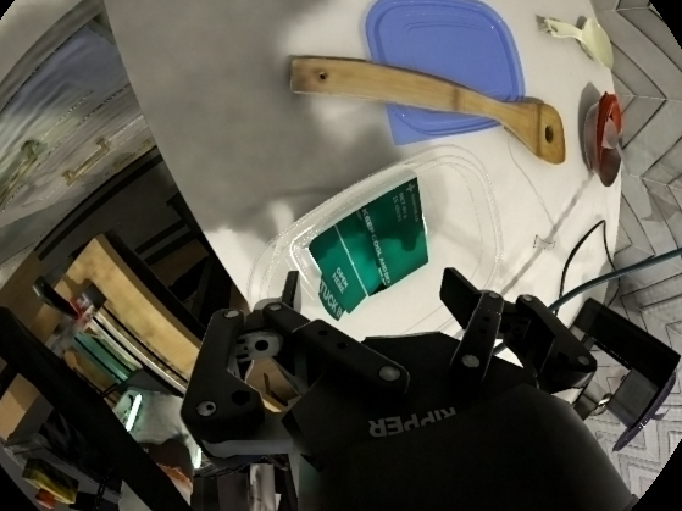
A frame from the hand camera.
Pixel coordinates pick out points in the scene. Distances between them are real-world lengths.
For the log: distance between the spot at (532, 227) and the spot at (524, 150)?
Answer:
91 mm
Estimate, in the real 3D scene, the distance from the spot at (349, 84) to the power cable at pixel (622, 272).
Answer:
345 mm
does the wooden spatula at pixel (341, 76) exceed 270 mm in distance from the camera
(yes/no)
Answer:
no
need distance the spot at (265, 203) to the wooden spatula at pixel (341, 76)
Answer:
96 mm
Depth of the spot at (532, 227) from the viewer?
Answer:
264 mm
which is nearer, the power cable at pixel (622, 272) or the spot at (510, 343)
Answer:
the spot at (510, 343)
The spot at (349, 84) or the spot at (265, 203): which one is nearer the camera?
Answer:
the spot at (349, 84)
